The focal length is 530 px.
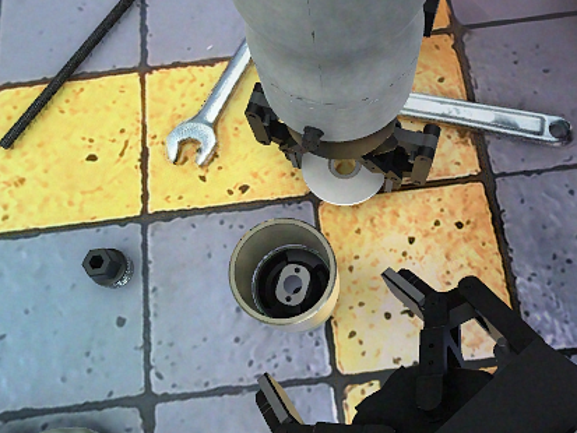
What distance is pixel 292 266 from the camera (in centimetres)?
39.8

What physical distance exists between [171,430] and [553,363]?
0.354 metres

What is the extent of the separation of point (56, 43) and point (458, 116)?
40.6 cm

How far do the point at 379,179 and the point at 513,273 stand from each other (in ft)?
0.450

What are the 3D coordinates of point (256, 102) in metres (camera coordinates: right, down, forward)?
(-0.022, -0.080, 0.374)

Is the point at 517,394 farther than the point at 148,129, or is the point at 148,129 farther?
the point at 148,129

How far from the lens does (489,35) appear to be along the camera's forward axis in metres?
0.497

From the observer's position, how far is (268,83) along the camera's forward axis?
25.9cm

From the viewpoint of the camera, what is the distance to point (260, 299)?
0.402 m

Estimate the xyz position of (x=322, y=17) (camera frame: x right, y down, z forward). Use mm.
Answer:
(12, -70, 185)

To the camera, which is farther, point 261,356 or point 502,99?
point 502,99

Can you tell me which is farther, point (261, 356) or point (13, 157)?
point (13, 157)

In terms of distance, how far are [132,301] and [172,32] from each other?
10.55 inches

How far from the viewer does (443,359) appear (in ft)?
0.784

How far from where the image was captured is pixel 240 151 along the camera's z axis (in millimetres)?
494

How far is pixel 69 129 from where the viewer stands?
52.2cm

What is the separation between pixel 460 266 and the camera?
44.0 centimetres
